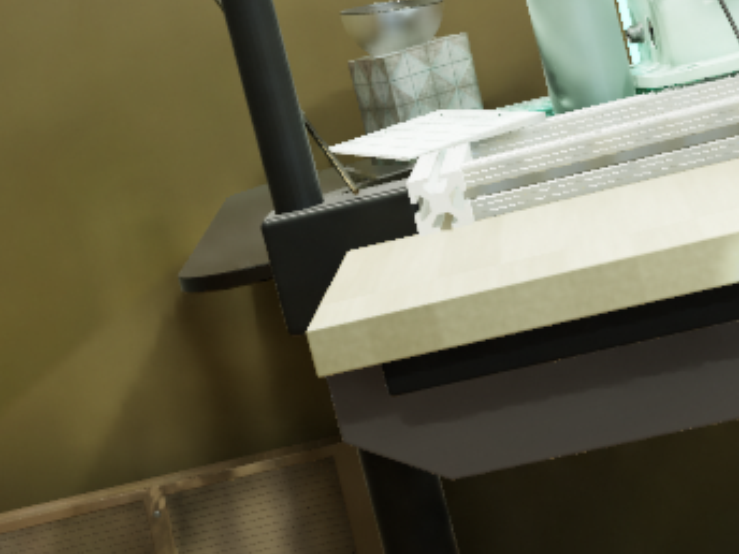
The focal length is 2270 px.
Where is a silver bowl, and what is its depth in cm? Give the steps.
Position in the image: (370, 22)
Edge pixels: (348, 34), (442, 18)
Span in pixels = √((442 − 348)² + (34 − 18)²) = 95 px
Actual span ≈ 11.0 cm
Depth = focal length × actual span ÷ span in pixels = 2270 × 11.0 ÷ 95 = 262.8 cm
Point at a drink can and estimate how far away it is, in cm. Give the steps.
Position in the image: (561, 9)
Edge pixels: (537, 46), (620, 25)
Span in pixels = √((620 − 537)² + (46 − 25)²) = 86 px
Actual span ≈ 6.6 cm
Depth = focal length × actual span ÷ span in pixels = 2270 × 6.6 ÷ 86 = 174.2 cm
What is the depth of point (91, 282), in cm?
289.0
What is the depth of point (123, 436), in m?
2.911
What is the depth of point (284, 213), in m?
1.592
